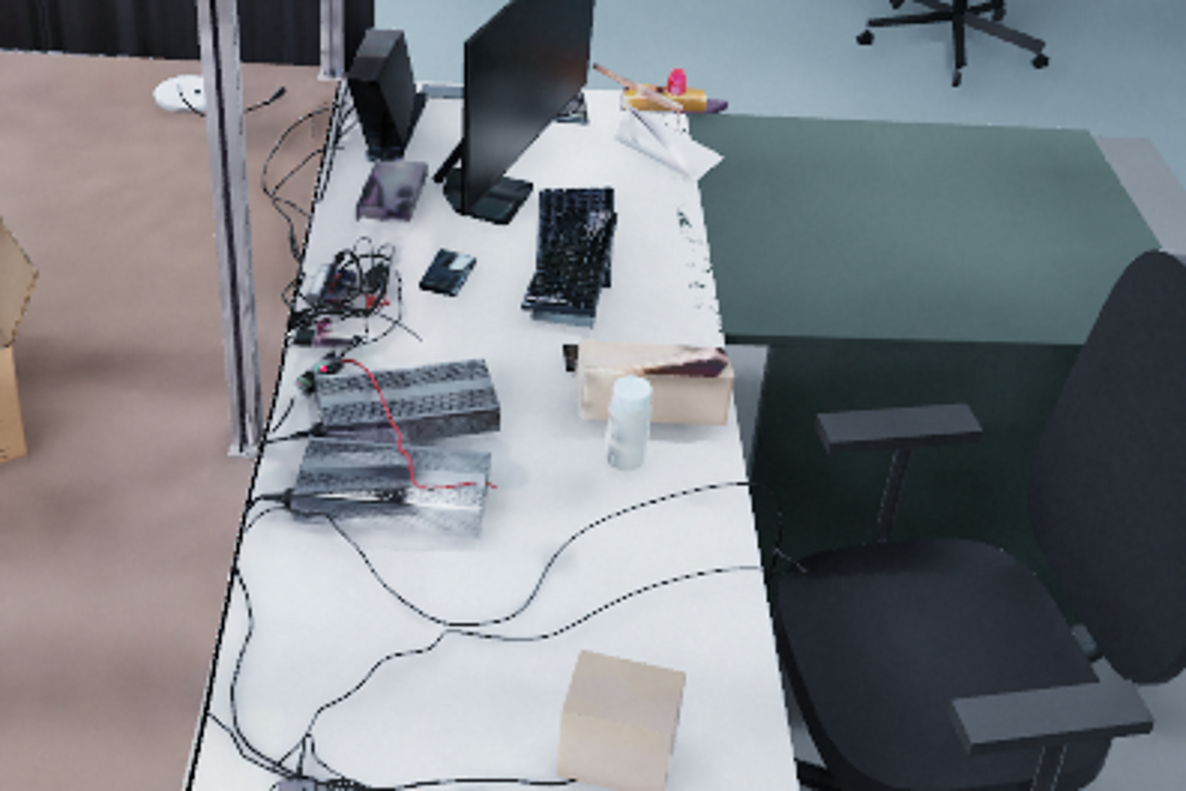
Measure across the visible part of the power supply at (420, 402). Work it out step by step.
Physical span ≈ 26.7 cm
Opposite edges: (317, 414), (496, 394)
Apparent span = √((496 - 317)² + (414 - 394)²) = 180 px
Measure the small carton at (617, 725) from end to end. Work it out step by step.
Physical span ≈ 14.8 cm
Opposite edges: (604, 787), (632, 662)
Apparent span = √((632 - 604)² + (787 - 662)²) = 128 px
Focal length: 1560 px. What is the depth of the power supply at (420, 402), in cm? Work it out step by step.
Depth = focal length × physical span / apparent span = 1560 × 26.7 / 180 = 231.4 cm
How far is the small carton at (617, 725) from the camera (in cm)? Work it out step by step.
Depth = focal length × physical span / apparent span = 1560 × 14.8 / 128 = 180.4 cm
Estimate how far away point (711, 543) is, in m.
2.207
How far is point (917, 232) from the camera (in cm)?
295.7
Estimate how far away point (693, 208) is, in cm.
295.8
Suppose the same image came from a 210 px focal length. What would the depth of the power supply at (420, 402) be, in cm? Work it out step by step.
Depth = focal length × physical span / apparent span = 210 × 26.7 / 180 = 31.1 cm
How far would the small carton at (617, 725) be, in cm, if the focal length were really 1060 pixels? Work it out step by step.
Depth = focal length × physical span / apparent span = 1060 × 14.8 / 128 = 122.6 cm
